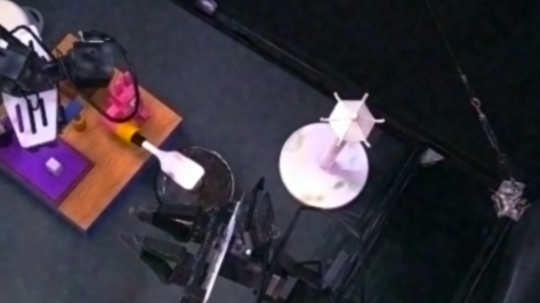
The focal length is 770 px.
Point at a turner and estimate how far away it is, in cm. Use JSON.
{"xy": [171, 161], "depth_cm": 107.1}
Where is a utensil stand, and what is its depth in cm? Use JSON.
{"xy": [325, 177], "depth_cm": 118.3}
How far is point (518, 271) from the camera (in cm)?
105.8
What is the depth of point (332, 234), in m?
1.178
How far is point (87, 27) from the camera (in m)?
1.217
